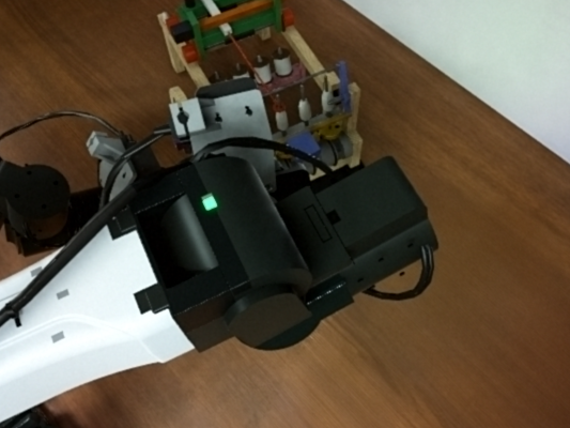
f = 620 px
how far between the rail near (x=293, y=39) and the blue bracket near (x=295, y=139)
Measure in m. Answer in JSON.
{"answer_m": 0.188}
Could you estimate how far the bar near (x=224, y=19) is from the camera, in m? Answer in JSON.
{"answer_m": 0.807}
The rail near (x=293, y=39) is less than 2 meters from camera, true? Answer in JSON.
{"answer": true}
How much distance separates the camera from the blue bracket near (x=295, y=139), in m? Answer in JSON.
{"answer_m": 0.748}
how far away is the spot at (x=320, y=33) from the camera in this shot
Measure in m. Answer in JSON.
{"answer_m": 0.999}
